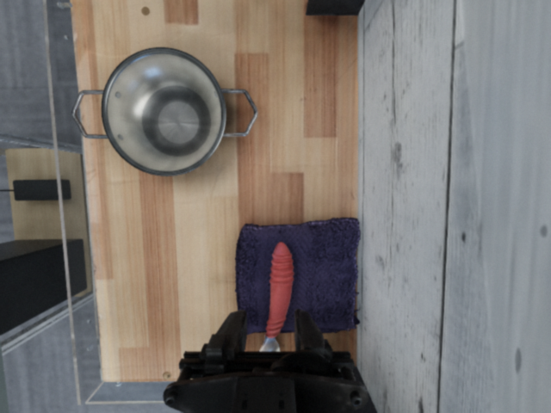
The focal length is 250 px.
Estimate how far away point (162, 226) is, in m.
0.230
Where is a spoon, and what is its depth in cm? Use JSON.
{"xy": [283, 283], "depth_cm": 20.4}
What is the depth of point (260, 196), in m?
0.227
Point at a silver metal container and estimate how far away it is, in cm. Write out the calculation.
Position in the image: (151, 95)
Opposite edges: (131, 165), (197, 59)
Size in pixels = sqrt((197 - 131)^2 + (165 - 59)^2) = 125 px
True size ≈ 9.7 cm
Depth = focal length * true size / size in pixels = 250 * 9.7 / 125 = 19.4 cm
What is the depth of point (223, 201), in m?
0.228
